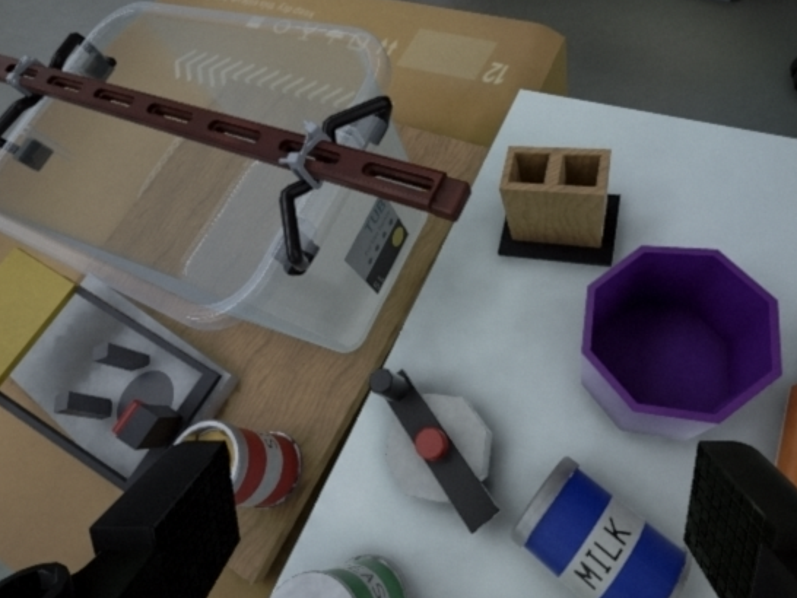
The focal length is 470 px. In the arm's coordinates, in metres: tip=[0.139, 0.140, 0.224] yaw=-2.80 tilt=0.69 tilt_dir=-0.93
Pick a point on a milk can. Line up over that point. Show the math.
Milk can: at (634, 550)
Spot straight below the gripper: (543, 493)
Error right in the picture ≈ 0.039 m
Error up in the picture ≈ -0.024 m
Picture right, in the arm's axes = (cos(yaw), sin(yaw)) = (cos(-2.80), sin(-2.80)) = (-0.942, -0.335)
Picture up, in the arm's axes = (-sin(yaw), cos(yaw)) = (0.335, -0.942)
Move = error right × picture right + error up × picture up = 0.039 × (-0.942, -0.335) + (-0.024) × (0.335, -0.942) = (-0.045, 0.010) m
Target = tip + move = (0.139, 0.140) + (-0.045, 0.010) = (0.094, 0.150) m
Distance to move = √((-0.045)² + 0.010²) = 0.046 m
Lined up already (within 0.02 m)? 0.046 ≥ 0.02, so no
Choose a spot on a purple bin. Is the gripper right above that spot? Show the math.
Purple bin: at (676, 325)
Spot straight below the gripper: (543, 493)
Error right in the picture ≈ 0.085 m
Error up in the picture ≈ 0.096 m
Picture right, in the arm's axes = (cos(yaw), sin(yaw)) = (cos(-2.80), sin(-2.80)) = (-0.942, -0.335)
Picture up, in the arm's axes = (-sin(yaw), cos(yaw)) = (0.335, -0.942)
Move = error right × picture right + error up × picture up = 0.085 × (-0.942, -0.335) + 0.096 × (0.335, -0.942) = (-0.048, -0.119) m
Target = tip + move = (0.139, 0.140) + (-0.048, -0.119) = (0.091, 0.021) m
Distance to move = √((-0.048)² + (-0.119)²) = 0.128 m
Lined up (within 0.02 m)? 0.128 ≥ 0.02, so no
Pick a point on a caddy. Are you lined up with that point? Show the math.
Caddy: at (539, 216)
Spot straight below the gripper: (543, 493)
Error right in the picture ≈ 0.008 m
Error up in the picture ≈ 0.165 m
Picture right, in the arm's axes = (cos(yaw), sin(yaw)) = (cos(-2.80), sin(-2.80)) = (-0.942, -0.335)
Picture up, in the arm's axes = (-sin(yaw), cos(yaw)) = (0.335, -0.942)
Move = error right × picture right + error up × picture up = 0.008 × (-0.942, -0.335) + 0.165 × (0.335, -0.942) = (0.048, -0.158) m
Target = tip + move = (0.139, 0.140) + (0.048, -0.158) = (0.187, -0.018) m
Distance to move = √(0.048² + (-0.158)²) = 0.165 m
Lined up (within 0.02 m)? 0.165 ≥ 0.02, so no
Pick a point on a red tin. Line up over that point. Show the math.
Red tin: at (272, 482)
Spot straight below the gripper: (543, 493)
Error right in the picture ≈ -0.181 m
Error up in the picture ≈ 0.006 m
Picture right, in the arm's axes = (cos(yaw), sin(yaw)) = (cos(-2.80), sin(-2.80)) = (-0.942, -0.335)
Picture up, in the arm's axes = (-sin(yaw), cos(yaw)) = (0.335, -0.942)
Move = error right × picture right + error up × picture up = -0.181 × (-0.942, -0.335) + 0.006 × (0.335, -0.942) = (0.173, 0.055) m
Target = tip + move = (0.139, 0.140) + (0.173, 0.055) = (0.312, 0.195) m
Distance to move = √(0.173² + 0.055²) = 0.182 m
Lined up already (within 0.02 m)? 0.182 ≥ 0.02, so no
